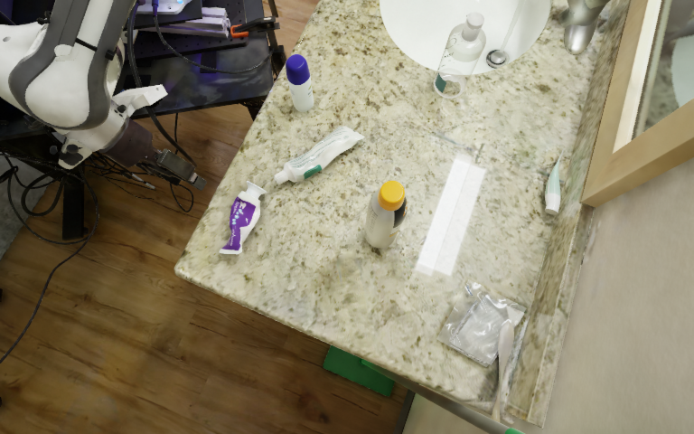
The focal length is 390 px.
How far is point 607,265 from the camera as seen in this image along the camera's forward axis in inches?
18.89

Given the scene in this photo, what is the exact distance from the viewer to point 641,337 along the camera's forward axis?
37.9 cm

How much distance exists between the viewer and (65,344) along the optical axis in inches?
54.25

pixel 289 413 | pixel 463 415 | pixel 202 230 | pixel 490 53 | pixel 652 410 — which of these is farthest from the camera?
pixel 289 413

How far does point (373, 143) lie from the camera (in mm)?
685

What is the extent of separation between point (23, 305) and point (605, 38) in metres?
1.933

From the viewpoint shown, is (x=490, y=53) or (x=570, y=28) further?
(x=490, y=53)

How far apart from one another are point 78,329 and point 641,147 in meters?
1.691

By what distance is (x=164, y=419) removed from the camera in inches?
51.41

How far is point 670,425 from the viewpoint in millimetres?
311

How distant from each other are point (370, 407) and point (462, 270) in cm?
90.1

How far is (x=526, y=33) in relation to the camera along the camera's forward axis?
0.901 meters

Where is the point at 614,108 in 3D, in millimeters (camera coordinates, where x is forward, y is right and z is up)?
(577, 400, 163)

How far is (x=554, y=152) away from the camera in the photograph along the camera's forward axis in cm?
67.8

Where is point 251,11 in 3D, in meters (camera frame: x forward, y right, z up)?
(0.917, -0.227, 0.489)

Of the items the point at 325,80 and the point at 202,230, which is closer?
the point at 202,230

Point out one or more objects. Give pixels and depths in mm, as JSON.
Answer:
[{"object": "clear bottle", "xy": [455, 60], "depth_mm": 614}, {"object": "faucet", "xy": [578, 14], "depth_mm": 723}, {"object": "white container", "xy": [303, 90], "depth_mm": 643}, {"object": "grey cylindrical container", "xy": [385, 231], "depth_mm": 526}, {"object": "white toothpaste tube", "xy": [311, 159], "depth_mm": 645}, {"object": "clear plastic packet", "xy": [474, 305], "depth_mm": 593}]

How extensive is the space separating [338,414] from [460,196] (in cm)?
98.6
